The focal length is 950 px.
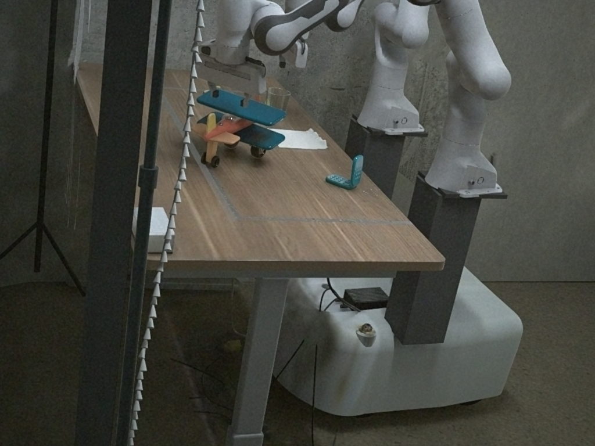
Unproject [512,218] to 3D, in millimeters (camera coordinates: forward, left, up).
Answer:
(4076, -925, 21)

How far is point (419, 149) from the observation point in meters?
3.788

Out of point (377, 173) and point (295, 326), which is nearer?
point (295, 326)

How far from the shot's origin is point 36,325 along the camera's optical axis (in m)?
3.265

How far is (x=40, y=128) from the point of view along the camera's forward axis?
3.292 m

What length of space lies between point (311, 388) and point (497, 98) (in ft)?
3.507

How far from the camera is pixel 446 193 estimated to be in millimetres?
2621

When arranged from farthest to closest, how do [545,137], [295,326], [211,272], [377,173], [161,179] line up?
[545,137] → [377,173] → [295,326] → [161,179] → [211,272]

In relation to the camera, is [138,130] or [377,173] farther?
[377,173]

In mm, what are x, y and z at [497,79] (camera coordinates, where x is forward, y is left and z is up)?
(2459, -520, 374)

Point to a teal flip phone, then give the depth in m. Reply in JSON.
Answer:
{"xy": [356, 165], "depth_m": 2.511}

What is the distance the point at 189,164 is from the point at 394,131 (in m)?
0.818

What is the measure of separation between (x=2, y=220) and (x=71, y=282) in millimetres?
354

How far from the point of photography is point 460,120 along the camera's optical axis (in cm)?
258.2

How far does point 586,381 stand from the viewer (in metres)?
3.545

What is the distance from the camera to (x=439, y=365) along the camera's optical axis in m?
2.975

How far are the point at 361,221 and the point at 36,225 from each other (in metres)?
1.447

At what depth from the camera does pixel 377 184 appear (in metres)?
3.146
